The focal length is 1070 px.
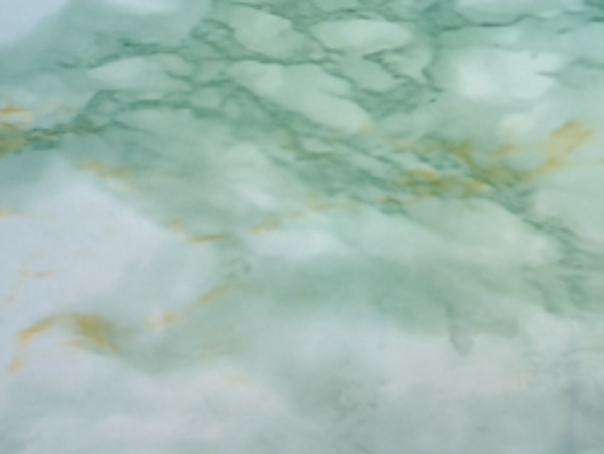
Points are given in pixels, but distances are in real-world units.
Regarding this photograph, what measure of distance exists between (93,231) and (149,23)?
0.060 metres

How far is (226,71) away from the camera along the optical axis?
262 millimetres

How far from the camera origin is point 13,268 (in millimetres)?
239

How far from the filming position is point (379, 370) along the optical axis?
0.732 feet

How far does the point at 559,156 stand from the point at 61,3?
13.1cm

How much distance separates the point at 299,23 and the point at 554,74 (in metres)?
0.064

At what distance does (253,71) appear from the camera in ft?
0.858

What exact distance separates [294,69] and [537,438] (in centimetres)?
10.6

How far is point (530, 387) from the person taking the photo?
0.220 meters

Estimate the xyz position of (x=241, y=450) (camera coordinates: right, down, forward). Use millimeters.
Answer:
(-12, 45, 216)

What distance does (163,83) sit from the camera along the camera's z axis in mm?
261

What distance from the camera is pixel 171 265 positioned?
23.7 cm

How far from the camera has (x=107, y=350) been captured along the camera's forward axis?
0.749 feet

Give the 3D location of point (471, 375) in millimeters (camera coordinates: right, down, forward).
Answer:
(35, 31, 221)

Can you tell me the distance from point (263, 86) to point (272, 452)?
91 millimetres

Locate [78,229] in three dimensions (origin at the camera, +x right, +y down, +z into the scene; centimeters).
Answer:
(-5.0, 0.1, 24.3)

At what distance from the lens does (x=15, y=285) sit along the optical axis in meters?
0.237
